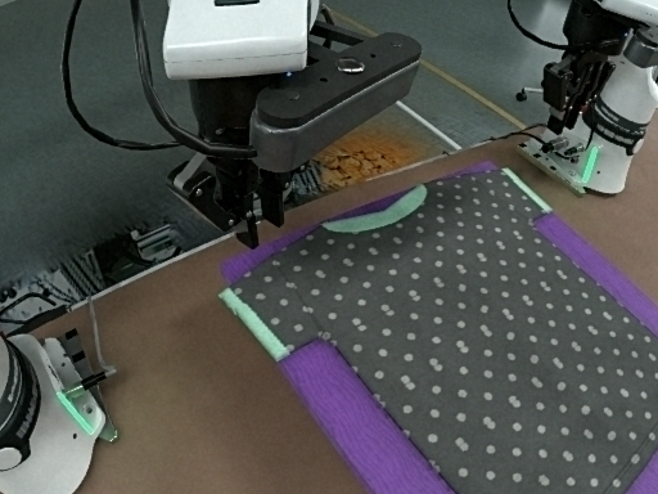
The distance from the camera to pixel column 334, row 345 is 46 centimeters.
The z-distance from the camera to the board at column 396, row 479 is 37 centimeters.
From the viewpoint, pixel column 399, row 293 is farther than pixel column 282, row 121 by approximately 31 centimeters.
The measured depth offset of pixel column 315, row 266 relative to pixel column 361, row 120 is 28 centimeters.
